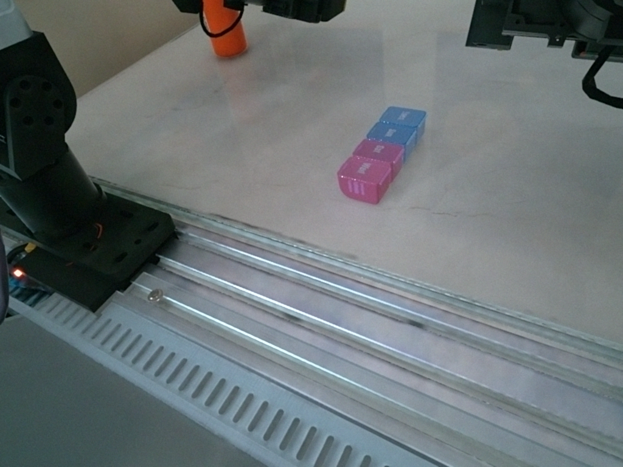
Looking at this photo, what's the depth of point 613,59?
8.2 inches.
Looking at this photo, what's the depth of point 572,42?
19.5 inches.
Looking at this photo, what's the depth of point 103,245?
13.1 inches.
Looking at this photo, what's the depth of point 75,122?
21.7 inches.
